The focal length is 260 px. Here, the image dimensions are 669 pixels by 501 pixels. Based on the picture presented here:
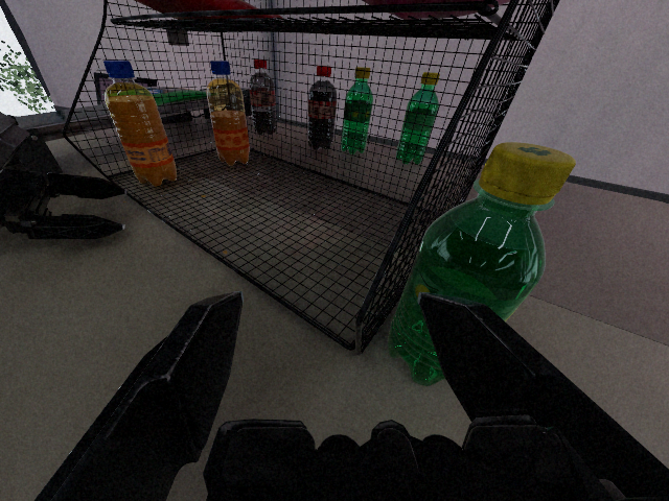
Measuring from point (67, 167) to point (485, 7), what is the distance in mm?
631

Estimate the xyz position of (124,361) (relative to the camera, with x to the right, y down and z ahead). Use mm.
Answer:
(-159, 84, 181)

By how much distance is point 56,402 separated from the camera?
156mm

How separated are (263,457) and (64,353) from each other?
0.260m

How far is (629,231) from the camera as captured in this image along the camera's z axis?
406mm

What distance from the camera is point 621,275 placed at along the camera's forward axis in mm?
321

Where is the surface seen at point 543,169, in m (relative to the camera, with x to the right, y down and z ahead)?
(0.078, -0.031, 0.104)

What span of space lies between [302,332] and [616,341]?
274mm

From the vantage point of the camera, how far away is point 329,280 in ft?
0.881

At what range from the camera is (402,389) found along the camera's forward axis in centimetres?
18.9

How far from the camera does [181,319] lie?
0.215 ft

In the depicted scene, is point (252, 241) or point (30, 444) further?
point (252, 241)

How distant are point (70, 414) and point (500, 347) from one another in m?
0.241

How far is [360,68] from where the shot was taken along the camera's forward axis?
498 millimetres

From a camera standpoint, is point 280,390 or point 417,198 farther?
point 280,390

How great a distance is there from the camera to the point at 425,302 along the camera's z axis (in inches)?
4.03

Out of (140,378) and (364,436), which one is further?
(364,436)

